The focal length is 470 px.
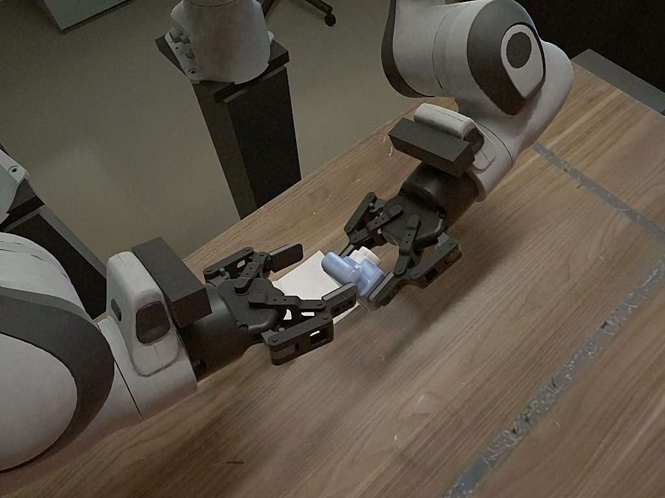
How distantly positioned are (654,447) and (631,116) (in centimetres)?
54.7

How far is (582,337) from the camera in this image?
61.4 centimetres

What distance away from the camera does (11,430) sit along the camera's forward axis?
0.214 meters

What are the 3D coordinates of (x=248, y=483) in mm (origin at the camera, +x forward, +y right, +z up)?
(538, -97, -271)

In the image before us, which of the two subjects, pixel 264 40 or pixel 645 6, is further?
pixel 645 6

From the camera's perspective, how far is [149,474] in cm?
54.5

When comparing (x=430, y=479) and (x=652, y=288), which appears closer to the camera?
(x=430, y=479)

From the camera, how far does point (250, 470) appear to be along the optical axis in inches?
21.45

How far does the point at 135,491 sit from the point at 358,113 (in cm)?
174.7

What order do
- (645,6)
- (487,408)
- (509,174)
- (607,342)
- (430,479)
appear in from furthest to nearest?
(645,6)
(509,174)
(607,342)
(487,408)
(430,479)

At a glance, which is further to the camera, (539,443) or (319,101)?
(319,101)

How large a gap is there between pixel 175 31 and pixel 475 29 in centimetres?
60.2

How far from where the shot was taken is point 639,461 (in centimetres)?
53.9

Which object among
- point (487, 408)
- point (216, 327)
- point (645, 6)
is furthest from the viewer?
point (645, 6)

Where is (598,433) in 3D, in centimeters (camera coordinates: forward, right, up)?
(55.5, 31.7, -22.0)

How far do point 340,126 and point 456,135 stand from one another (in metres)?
1.587

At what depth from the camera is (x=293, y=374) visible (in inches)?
23.58

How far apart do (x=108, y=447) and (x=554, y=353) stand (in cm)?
56.9

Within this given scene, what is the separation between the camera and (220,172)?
1.876 metres

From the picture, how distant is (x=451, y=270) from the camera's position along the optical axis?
66.7 cm

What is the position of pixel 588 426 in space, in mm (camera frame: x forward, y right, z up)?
(560, 307, -213)

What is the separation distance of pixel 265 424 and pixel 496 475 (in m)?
0.277

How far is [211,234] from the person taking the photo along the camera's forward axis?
1.731 m
